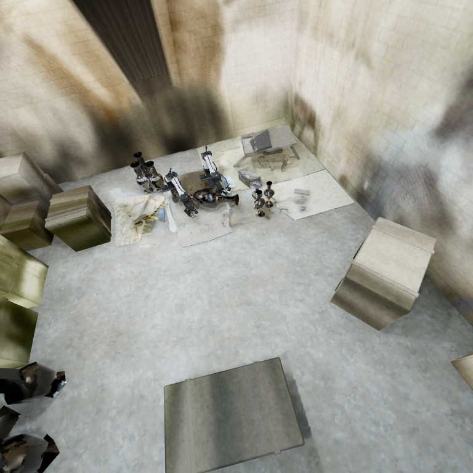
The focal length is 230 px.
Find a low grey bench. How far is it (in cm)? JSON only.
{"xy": [254, 141], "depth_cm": 270.3}
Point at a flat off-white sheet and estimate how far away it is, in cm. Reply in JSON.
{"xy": [326, 196], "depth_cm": 251.3}
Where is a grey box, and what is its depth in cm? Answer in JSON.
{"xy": [251, 176], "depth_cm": 266.9}
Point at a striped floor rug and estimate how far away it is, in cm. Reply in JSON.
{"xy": [125, 217], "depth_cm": 262.1}
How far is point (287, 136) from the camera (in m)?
2.76
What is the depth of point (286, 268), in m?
2.06
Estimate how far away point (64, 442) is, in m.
1.48
